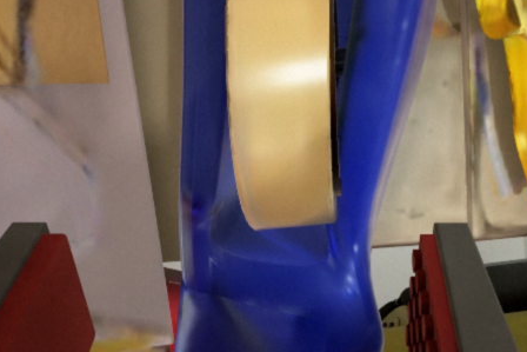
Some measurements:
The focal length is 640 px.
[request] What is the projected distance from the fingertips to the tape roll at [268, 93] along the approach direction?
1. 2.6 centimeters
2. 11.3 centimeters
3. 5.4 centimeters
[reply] 3
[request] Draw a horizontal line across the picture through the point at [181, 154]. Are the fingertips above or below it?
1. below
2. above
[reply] 1
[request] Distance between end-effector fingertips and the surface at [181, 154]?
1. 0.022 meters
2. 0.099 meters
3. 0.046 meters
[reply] 2
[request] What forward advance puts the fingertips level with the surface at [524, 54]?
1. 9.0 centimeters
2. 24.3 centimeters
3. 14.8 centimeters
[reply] 3
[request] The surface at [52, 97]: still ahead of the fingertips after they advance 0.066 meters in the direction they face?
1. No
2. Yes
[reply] 2
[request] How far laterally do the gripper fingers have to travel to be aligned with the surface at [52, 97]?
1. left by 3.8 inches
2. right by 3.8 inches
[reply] 1
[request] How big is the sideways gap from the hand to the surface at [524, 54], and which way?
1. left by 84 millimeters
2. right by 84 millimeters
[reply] 2
